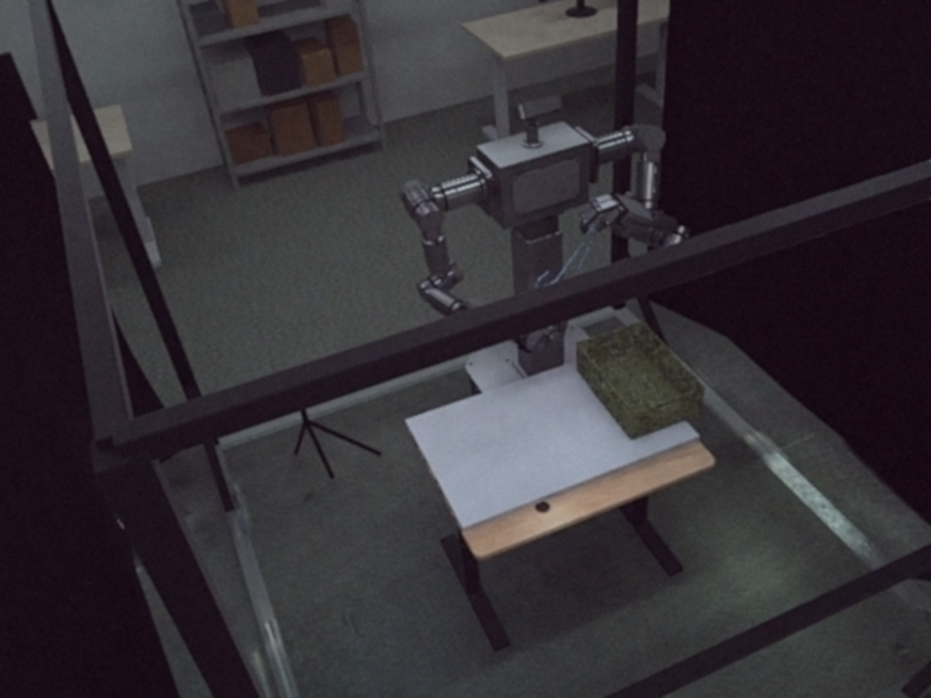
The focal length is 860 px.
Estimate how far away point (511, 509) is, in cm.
253.8
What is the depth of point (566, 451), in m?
2.694
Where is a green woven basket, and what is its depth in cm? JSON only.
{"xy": [649, 423], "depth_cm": 269.1}
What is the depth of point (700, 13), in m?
3.253
